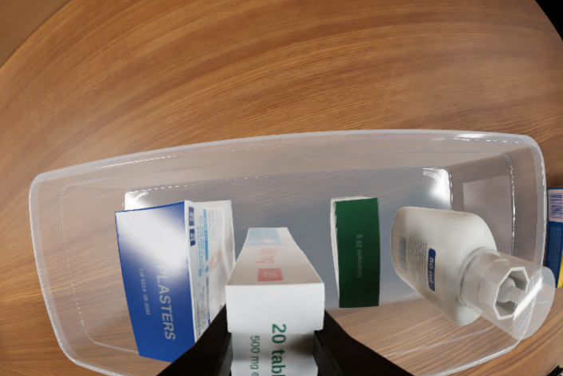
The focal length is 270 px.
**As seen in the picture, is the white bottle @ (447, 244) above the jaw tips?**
Yes.

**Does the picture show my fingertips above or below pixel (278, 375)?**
The fingertips appear above pixel (278, 375) in the picture.

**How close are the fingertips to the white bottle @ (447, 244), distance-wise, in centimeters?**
Straight-line range from the fingertips to the white bottle @ (447, 244): 9.3 centimetres.

